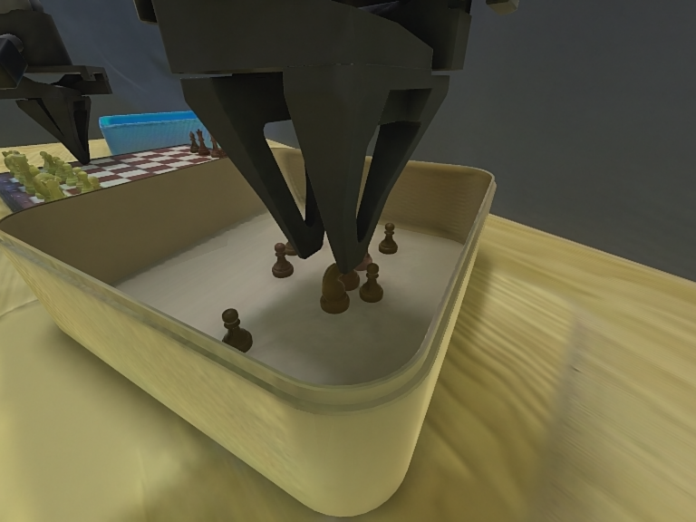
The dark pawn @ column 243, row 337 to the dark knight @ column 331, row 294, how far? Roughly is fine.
4 cm
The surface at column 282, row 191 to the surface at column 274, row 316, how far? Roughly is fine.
6 cm
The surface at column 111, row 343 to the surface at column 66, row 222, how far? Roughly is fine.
9 cm
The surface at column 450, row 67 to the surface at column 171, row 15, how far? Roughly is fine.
8 cm
